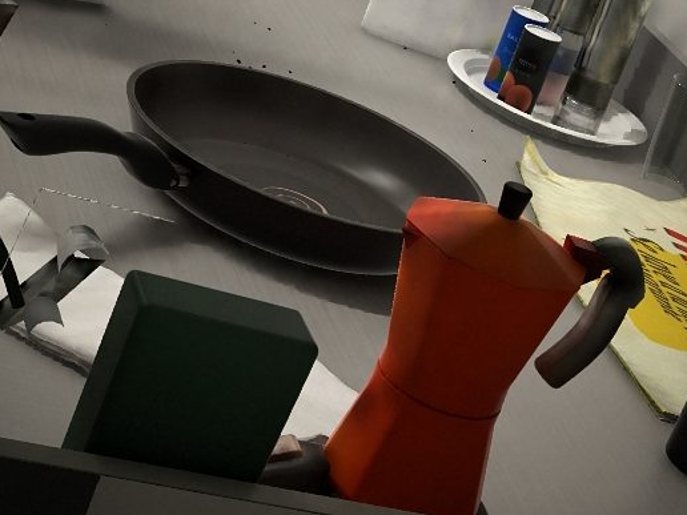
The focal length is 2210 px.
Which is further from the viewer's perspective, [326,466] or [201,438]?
[326,466]

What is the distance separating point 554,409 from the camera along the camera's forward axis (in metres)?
1.64

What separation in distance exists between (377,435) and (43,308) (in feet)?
0.91

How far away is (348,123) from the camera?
6.403 feet

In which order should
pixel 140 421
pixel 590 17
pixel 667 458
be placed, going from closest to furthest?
1. pixel 140 421
2. pixel 667 458
3. pixel 590 17

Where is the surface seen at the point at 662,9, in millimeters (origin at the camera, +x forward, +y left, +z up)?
(2462, -356, 276)

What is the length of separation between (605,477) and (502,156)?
0.66 meters

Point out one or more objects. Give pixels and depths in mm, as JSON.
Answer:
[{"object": "black frying pan", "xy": [221, 124], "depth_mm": 1921}, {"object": "small black pepper shaker", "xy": [534, 37], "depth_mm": 2274}, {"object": "white plate", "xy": [463, 65], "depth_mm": 2360}, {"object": "orange moka pot", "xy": [445, 370], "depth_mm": 1250}, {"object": "dark green box", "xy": [242, 378], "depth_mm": 1115}, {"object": "drinking glass", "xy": [671, 151], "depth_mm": 2209}]

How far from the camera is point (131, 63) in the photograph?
2.03m

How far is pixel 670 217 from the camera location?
2154 mm

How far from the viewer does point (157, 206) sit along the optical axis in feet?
5.68

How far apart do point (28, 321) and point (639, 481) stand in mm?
646

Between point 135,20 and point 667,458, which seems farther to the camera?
point 135,20

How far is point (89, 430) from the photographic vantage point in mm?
1115

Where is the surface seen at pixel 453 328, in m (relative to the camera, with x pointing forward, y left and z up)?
(1.236, -0.061, -0.039)

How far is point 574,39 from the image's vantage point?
92.82 inches

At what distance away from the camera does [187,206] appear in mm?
1723

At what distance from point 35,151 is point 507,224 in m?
0.44
